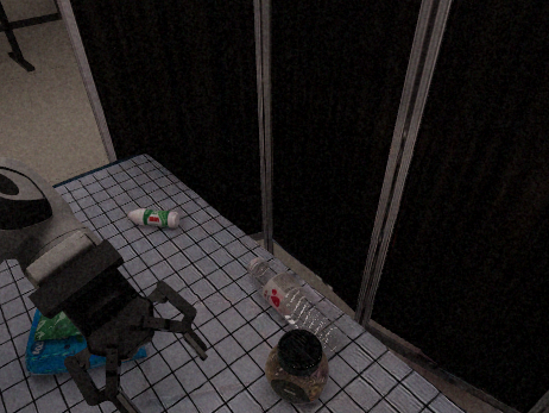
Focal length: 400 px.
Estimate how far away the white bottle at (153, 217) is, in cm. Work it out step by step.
Physical size: about 12.2 cm
Endpoints: (127, 215), (179, 220)
Apparent size = sqrt((179 - 127)^2 + (220 - 215)^2) = 52 px
Depth = focal length * physical size / apparent size = 400 * 12.2 / 52 = 93.8 cm
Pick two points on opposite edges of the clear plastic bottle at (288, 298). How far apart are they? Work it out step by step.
Physical size: about 20.2 cm
Endpoints: (255, 266), (339, 347)
Apparent size = sqrt((339 - 255)^2 + (347 - 266)^2) = 117 px
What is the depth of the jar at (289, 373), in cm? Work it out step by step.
Physical size: about 8.9 cm
Endpoints: (265, 369), (326, 381)
Apparent size = sqrt((326 - 265)^2 + (381 - 369)^2) = 62 px
Depth = focal length * physical size / apparent size = 400 * 8.9 / 62 = 57.4 cm
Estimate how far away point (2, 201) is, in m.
0.37
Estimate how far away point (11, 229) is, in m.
0.38
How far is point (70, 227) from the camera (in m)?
0.46
